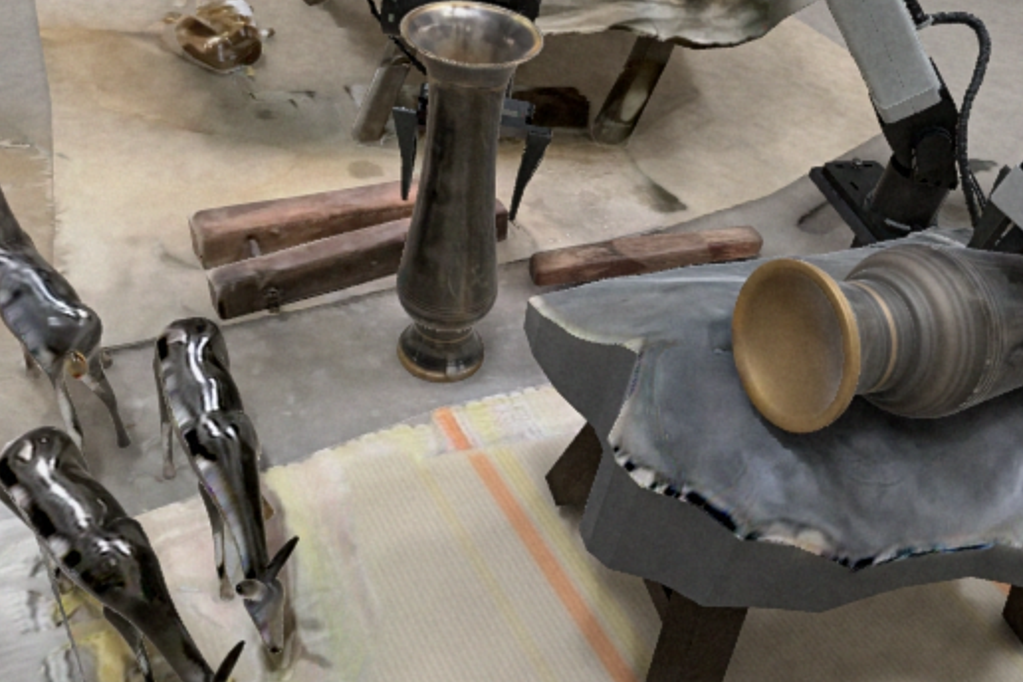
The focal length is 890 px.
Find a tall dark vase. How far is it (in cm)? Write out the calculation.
Pixel: (946, 312)
Edge pixels: (930, 243), (949, 413)
Apparent size = √((949 − 930)² + (413 − 243)²) = 171 px
True size ≈ 8.8 cm
Depth = focal length × true size ÷ apparent size = 890 × 8.8 ÷ 171 = 45.8 cm
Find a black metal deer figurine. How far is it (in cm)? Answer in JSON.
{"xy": [70, 518], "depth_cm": 54.0}
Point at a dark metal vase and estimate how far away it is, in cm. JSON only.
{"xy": [458, 86], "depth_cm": 66.0}
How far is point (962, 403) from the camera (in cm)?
45.5
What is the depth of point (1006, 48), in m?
1.64
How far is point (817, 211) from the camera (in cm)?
115.8
